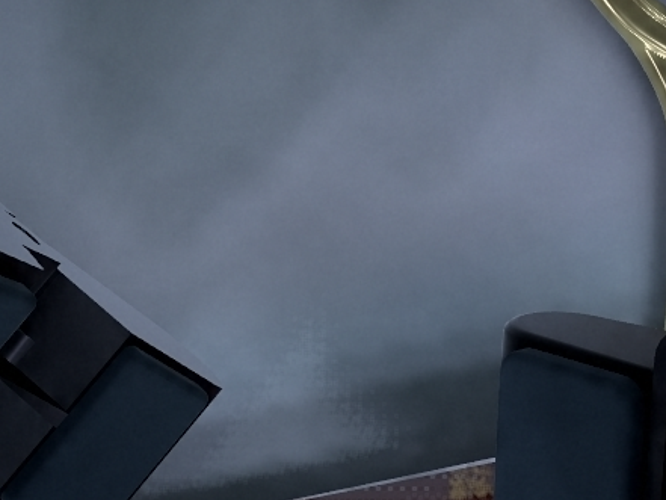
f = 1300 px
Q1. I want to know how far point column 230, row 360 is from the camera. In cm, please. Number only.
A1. 23.6

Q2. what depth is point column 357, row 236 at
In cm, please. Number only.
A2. 22.9

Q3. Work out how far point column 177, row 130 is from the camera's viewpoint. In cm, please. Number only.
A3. 23.2

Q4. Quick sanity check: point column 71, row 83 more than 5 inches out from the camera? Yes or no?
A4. Yes.

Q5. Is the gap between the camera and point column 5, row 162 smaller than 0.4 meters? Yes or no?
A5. Yes.

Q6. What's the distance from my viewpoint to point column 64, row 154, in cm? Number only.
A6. 23.6

